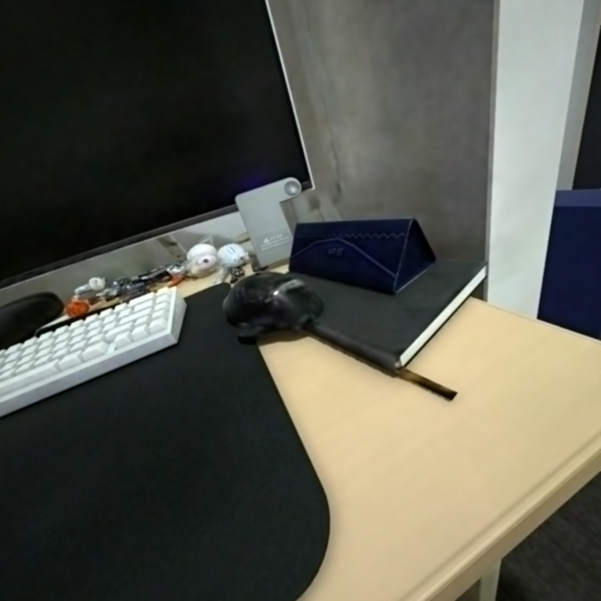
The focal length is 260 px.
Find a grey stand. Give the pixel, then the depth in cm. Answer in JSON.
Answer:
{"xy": [270, 228], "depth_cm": 43.0}

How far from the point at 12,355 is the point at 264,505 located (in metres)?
0.386

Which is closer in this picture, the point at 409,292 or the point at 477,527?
the point at 477,527

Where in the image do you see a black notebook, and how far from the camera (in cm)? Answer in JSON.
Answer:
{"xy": [432, 298], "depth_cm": 20.6}

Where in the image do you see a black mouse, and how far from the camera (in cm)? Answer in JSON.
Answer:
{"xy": [297, 309], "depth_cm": 22.2}

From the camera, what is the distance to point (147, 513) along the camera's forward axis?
13.6 centimetres

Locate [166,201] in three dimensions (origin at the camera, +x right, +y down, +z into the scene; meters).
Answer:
(-0.252, -0.186, 0.484)

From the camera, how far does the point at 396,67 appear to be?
0.330 metres

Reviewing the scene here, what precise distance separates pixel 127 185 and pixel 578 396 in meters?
0.619

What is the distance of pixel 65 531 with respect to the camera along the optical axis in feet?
0.460

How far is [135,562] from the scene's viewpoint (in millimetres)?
118

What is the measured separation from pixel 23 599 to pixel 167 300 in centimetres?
26.1

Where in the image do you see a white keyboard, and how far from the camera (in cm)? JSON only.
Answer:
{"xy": [44, 379], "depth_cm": 27.1}

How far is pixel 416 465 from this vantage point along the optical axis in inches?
4.80

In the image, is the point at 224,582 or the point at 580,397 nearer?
the point at 224,582

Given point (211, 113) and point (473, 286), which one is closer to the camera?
point (473, 286)

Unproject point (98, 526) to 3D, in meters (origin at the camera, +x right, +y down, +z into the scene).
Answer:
(-0.108, 0.121, 0.138)

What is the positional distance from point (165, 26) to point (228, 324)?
1.480 ft

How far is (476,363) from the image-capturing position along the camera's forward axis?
16.0 centimetres

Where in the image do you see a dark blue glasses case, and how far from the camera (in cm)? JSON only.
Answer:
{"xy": [376, 263], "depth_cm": 23.8}

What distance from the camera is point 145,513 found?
13.6 cm

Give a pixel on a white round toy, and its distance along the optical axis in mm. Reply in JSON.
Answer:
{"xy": [204, 253], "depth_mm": 515}

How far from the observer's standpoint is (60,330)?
333 mm
